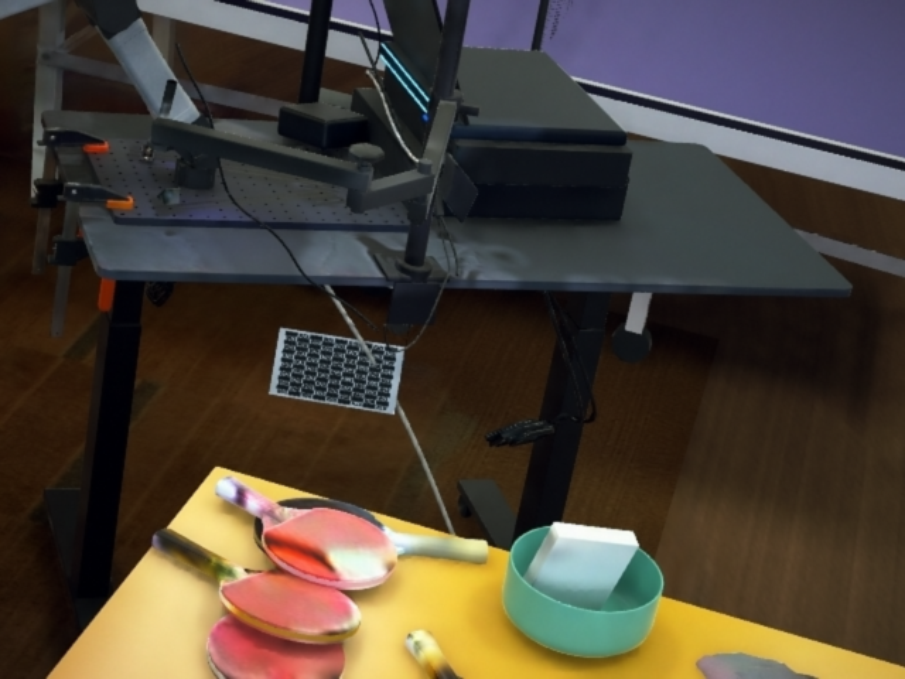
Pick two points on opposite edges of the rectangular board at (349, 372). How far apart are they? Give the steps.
True span ≈ 22.6 cm
Endpoints: (274, 360), (399, 381)
Apparent span = √((399 − 274)² + (381 − 360)²) = 127 px
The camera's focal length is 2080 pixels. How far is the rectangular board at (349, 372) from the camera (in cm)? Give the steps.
Depth = focal length × true span / apparent span = 2080 × 22.6 / 127 = 370.1 cm
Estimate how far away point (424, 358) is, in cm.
453.2
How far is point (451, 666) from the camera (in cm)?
221.1
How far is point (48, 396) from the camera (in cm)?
411.2
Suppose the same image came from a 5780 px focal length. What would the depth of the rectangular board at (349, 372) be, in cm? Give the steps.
Depth = focal length × true span / apparent span = 5780 × 22.6 / 127 = 1028.6 cm
